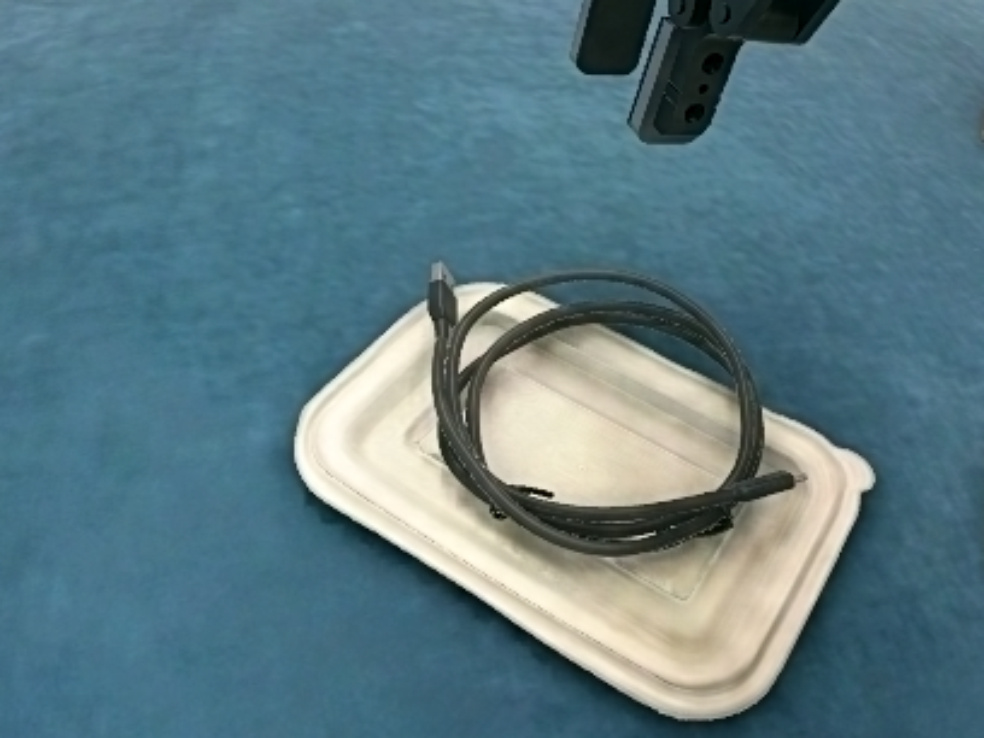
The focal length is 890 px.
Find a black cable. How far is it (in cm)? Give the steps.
Location: (464, 444)
Edges: (434, 407), (761, 416)
Size in the image = √((761 - 434)² + (416 - 407)²) = 327 px
True size ≈ 11.4 cm
Distance = focal length · true size / size in the image = 890 · 11.4 / 327 = 31.0 cm
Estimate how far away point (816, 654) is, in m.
0.271
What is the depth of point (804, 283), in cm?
39.4
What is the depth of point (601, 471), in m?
0.311
